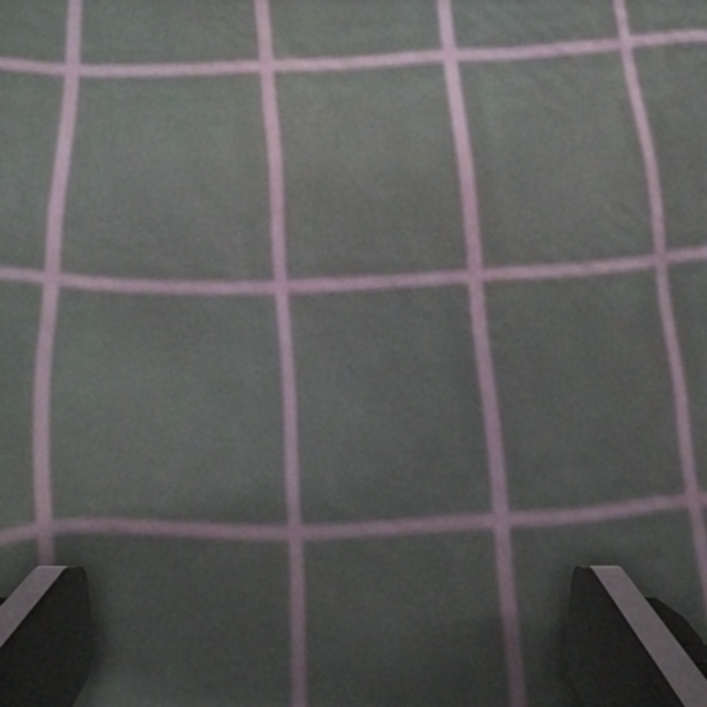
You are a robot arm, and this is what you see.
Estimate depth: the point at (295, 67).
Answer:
The depth is 136 mm.
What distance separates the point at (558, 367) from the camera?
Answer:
It's roughly 126 mm from the lens.
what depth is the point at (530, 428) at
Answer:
That's 124 mm.
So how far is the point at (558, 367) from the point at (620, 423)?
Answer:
About 16 mm.
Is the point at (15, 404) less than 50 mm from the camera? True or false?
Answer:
False
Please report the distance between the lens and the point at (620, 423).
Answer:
About 124 mm.
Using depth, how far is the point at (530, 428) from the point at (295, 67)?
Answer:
Estimated: 92 mm.
